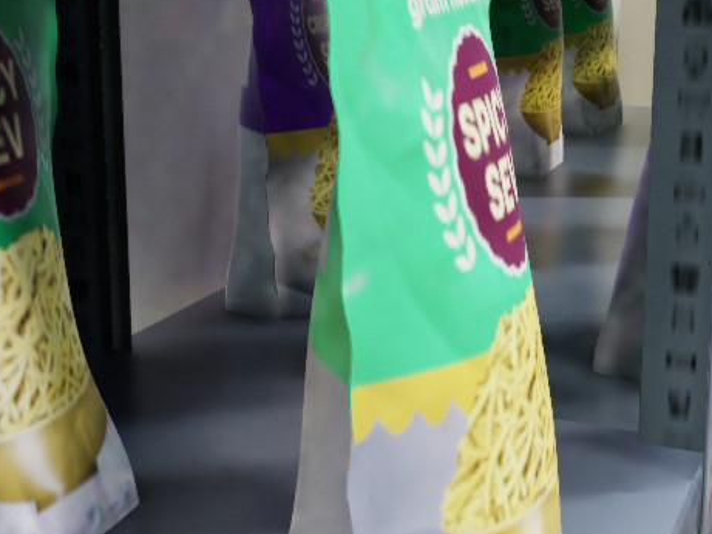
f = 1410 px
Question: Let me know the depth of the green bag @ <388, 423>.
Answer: 0.42 metres

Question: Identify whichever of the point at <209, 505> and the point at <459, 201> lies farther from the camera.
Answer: the point at <209, 505>

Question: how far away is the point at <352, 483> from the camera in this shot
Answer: 0.42 metres

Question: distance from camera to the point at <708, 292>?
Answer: 0.66 metres

